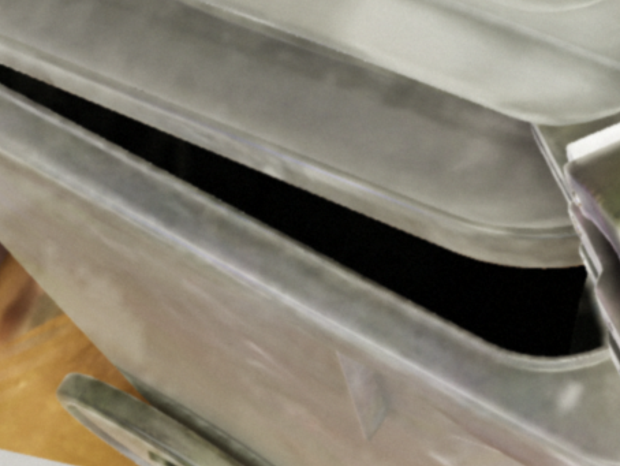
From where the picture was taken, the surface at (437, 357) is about 53.3 cm away.
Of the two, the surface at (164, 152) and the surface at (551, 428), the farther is the surface at (164, 152).
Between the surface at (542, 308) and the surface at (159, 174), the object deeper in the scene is the surface at (542, 308).
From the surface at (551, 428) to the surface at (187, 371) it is 50.7 cm.
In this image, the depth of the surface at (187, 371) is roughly 99.6 cm.
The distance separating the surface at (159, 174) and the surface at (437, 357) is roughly 12.8 cm.
